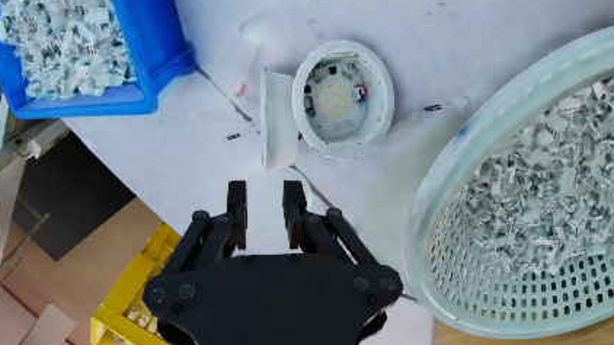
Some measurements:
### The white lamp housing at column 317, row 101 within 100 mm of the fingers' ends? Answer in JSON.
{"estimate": true}

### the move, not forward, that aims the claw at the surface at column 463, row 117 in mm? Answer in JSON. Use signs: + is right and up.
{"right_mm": 144, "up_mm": 12}

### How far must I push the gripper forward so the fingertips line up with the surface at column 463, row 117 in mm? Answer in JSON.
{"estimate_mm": 50}

